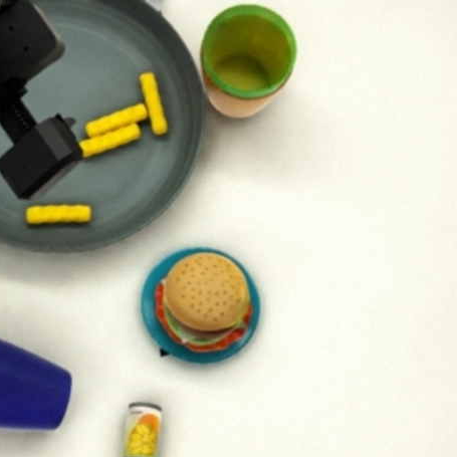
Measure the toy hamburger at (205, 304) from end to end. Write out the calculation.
True size ≈ 8.4 cm
Opposite edges: (177, 263), (232, 342)
Apparent size = √((232 - 177)² + (342 - 263)²) = 96 px
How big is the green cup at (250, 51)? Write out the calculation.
True size ≈ 8.0 cm
Opposite edges: (250, 4), (250, 98)
Apparent size = 98 - 4 = 94 px
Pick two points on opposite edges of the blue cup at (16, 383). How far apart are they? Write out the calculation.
True size ≈ 6.6 cm
Opposite edges: (5, 428), (25, 349)
Apparent size = √((25 - 5)² + (428 - 349)²) = 81 px
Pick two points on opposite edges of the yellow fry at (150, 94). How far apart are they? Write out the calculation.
True size ≈ 5.4 cm
Opposite edges: (145, 73), (161, 133)
Apparent size = √((161 - 145)² + (133 - 73)²) = 62 px
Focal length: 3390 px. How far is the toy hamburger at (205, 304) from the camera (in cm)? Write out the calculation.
Distance = focal length × true size / apparent size = 3390 × 8.4 / 96 = 296.6 cm
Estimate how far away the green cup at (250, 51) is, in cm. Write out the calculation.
Distance = focal length × true size / apparent size = 3390 × 8.0 / 94 = 288.5 cm
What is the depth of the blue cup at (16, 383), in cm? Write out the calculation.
Distance = focal length × true size / apparent size = 3390 × 6.6 / 81 = 276.2 cm
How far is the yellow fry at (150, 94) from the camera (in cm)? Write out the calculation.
Distance = focal length × true size / apparent size = 3390 × 5.4 / 62 = 295.3 cm
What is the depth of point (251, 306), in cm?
280.4
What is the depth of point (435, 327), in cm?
282.2
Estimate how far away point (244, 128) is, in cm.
286.6
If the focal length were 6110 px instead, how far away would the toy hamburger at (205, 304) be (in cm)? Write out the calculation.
Distance = focal length × true size / apparent size = 6110 × 8.4 / 96 = 534.6 cm
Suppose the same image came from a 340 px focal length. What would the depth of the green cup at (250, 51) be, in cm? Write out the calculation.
Distance = focal length × true size / apparent size = 340 × 8.0 / 94 = 28.9 cm
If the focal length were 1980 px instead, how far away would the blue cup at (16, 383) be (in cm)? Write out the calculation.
Distance = focal length × true size / apparent size = 1980 × 6.6 / 81 = 161.3 cm
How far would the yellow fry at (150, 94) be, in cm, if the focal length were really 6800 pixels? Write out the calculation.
Distance = focal length × true size / apparent size = 6800 × 5.4 / 62 = 592.3 cm
